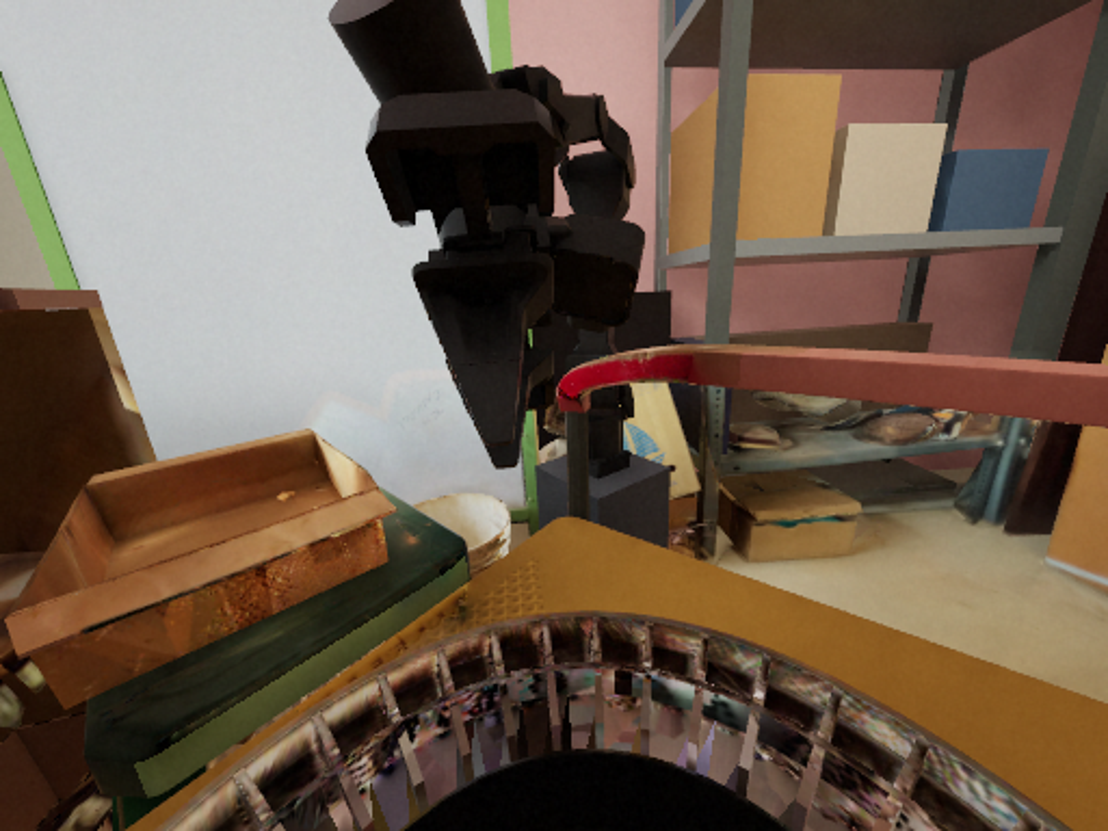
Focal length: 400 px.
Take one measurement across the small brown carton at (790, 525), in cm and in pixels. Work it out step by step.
True size ≈ 25.8 cm
Edge pixels: (785, 471), (793, 558)
Size in pixels = √((793 − 785)² + (558 − 471)²) = 87 px
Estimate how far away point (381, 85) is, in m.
0.186
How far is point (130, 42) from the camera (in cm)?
69.0
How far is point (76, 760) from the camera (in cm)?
60.4
